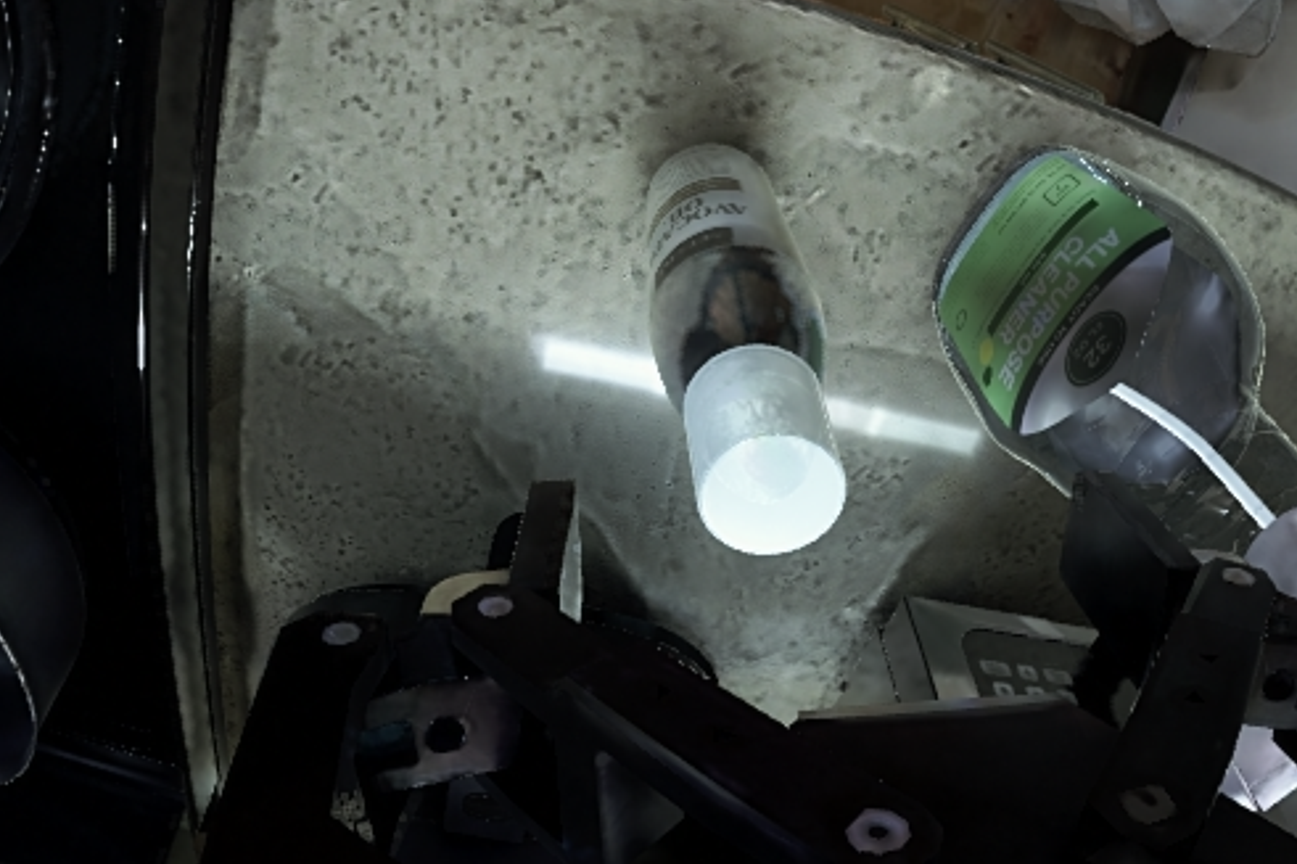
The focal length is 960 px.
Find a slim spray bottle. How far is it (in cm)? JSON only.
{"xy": [703, 281], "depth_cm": 25.8}
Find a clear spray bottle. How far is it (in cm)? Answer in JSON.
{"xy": [1126, 291], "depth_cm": 28.3}
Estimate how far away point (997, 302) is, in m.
0.349
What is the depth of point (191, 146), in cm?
33.8
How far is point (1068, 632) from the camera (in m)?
0.481
